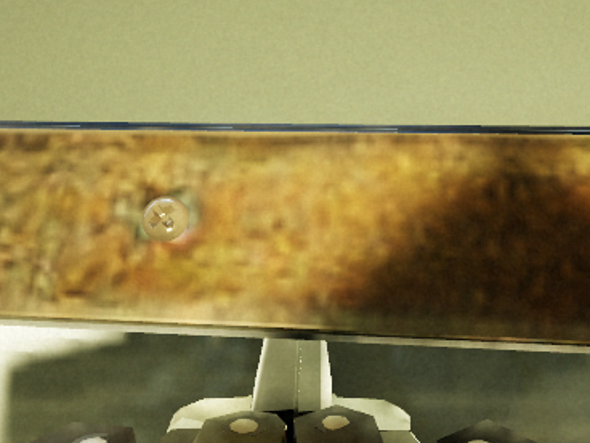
distance from camera to the point at (x=472, y=169)?
1. 3.9 centimeters 2. 11.4 centimeters 3. 6.7 centimeters 4. 2.3 centimeters
2
Work out how far the point at (x=550, y=369) is from the camera's viewpoint.
1. 35.2 centimeters 2. 24.3 centimeters 3. 16.8 centimeters
3
need distance the point at (x=53, y=296) to the point at (x=260, y=260)
1. 3.3 centimeters 2. 2.0 centimeters
1
What's the range from the camera to the point at (x=260, y=260)?
1. 11.5 centimeters 2. 18.7 centimeters 3. 30.3 centimeters 4. 49.3 centimeters
1
checking depth order, the point at (x=39, y=392) or the point at (x=53, y=296) nearer the camera?
1. the point at (x=39, y=392) 2. the point at (x=53, y=296)
2
Is the point at (x=114, y=403) in front of the point at (x=587, y=273), as seen from the camera?
1. No 2. Yes
1
distance the point at (x=39, y=392) and the point at (x=587, y=273)
1. 62.0 centimeters 2. 28.7 centimeters 3. 13.3 centimeters 4. 6.1 centimeters
3
